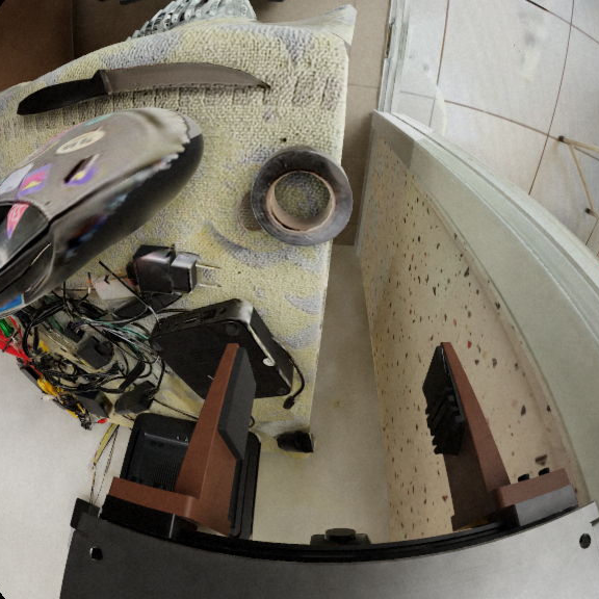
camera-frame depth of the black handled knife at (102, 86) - 13.3 cm
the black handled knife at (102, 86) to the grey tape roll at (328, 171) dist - 17.8 cm
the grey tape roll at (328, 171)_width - 6.7 cm
